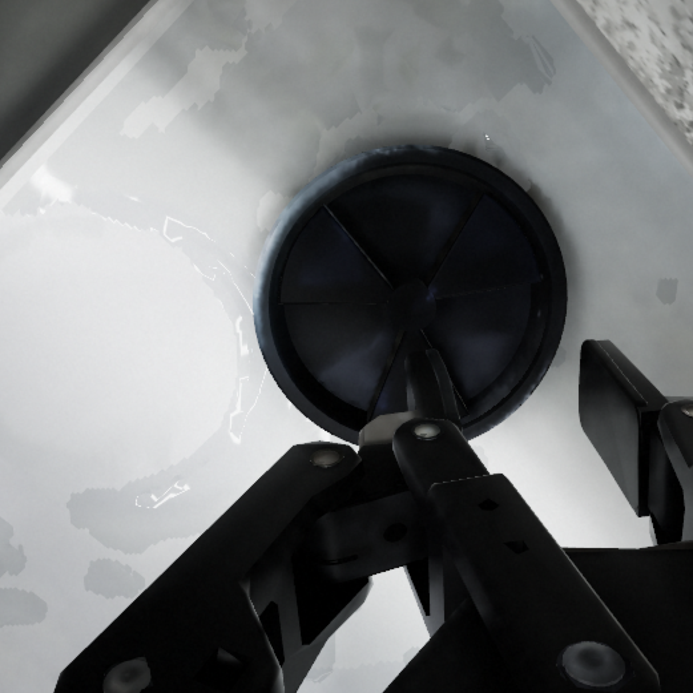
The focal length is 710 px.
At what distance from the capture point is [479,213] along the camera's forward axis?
193 mm

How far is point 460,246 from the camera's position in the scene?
196 mm

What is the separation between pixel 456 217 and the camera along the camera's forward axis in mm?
203

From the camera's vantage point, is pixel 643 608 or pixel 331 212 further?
pixel 331 212

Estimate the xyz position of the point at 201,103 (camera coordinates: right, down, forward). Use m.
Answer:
(-0.040, -0.068, 0.197)

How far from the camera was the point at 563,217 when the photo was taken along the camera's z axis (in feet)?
0.68

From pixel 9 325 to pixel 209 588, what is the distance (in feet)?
0.50

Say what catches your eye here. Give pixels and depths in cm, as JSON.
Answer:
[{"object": "black sink stopper", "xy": [370, 250], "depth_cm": 20.5}]

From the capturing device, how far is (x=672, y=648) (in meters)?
0.08

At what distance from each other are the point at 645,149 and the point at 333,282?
98 millimetres

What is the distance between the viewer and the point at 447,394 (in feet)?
0.46

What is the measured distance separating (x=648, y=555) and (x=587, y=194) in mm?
136

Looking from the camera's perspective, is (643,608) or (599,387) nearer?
(643,608)

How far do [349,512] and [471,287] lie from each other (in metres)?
0.10

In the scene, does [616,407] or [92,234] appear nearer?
[616,407]

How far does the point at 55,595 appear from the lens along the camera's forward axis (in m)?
0.24

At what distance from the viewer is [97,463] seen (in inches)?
8.92

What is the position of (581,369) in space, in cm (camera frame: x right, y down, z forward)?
(5.5, 0.5, 16.4)
